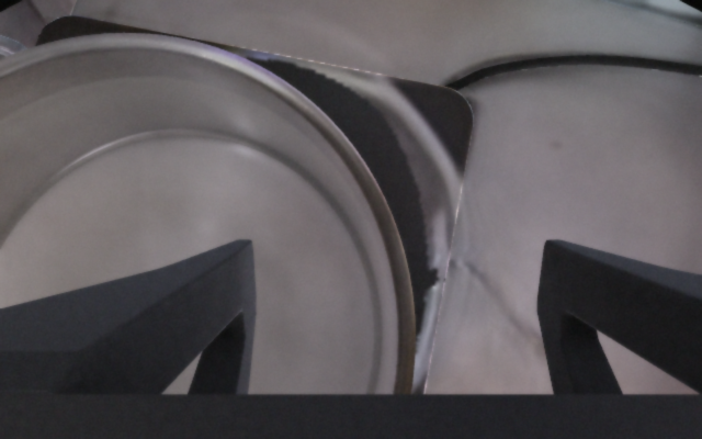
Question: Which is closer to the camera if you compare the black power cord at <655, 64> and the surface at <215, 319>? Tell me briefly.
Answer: That would be the surface at <215, 319>.

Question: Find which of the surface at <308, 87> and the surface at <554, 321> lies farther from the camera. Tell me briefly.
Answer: The surface at <308, 87> sits farther back.

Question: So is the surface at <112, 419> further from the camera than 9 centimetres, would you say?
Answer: nope

